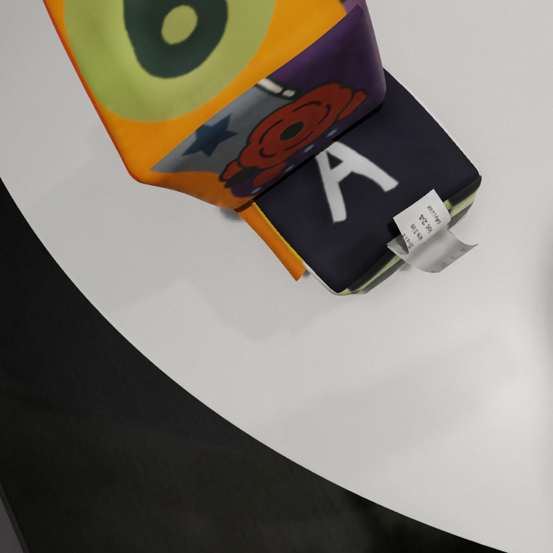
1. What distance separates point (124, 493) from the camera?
44.3 in.
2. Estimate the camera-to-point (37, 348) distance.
48.0 in.
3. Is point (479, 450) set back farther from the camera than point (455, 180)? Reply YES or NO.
YES.
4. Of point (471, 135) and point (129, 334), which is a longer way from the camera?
Point (129, 334).
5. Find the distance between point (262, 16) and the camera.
5.8 in.
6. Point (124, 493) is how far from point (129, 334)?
36.3 in.
